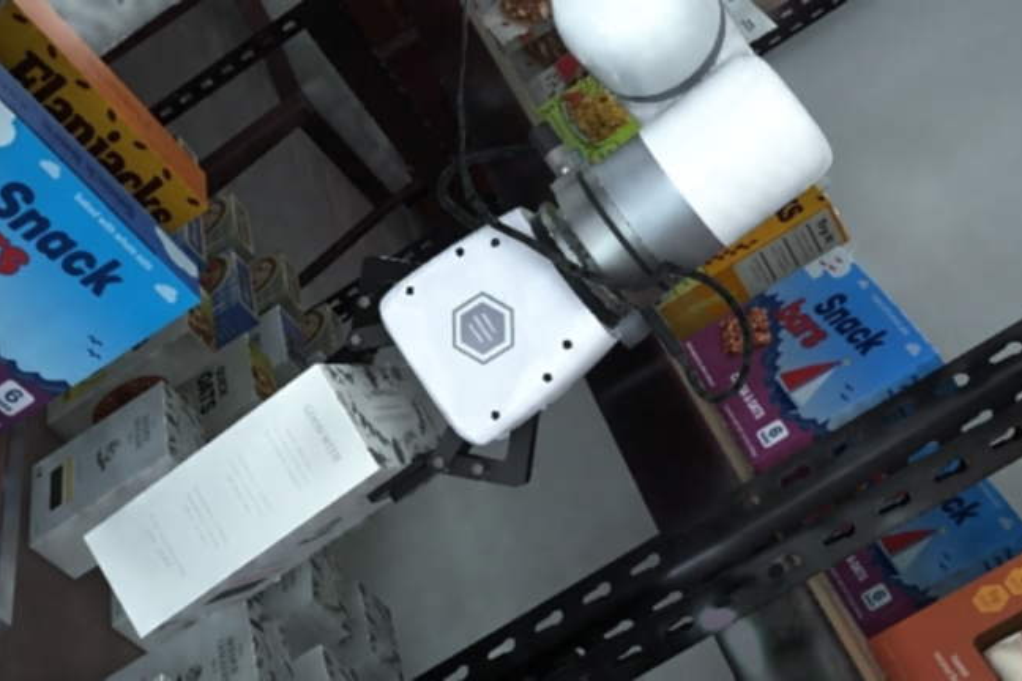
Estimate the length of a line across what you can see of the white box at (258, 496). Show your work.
Actual size ~ 20.3 cm
Edge pixels: (116, 595), (413, 390)
Size in the image = sqrt((413 - 116)**2 + (595 - 390)**2) = 361 px
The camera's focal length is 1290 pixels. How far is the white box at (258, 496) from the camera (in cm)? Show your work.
Distance = focal length * actual size / size in the image = 1290 * 20.3 / 361 = 72.5 cm
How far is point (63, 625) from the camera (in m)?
1.254
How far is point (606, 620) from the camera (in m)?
0.804
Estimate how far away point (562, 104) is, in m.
1.250
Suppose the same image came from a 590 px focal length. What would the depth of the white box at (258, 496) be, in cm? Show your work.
Distance = focal length * actual size / size in the image = 590 * 20.3 / 361 = 33.2 cm
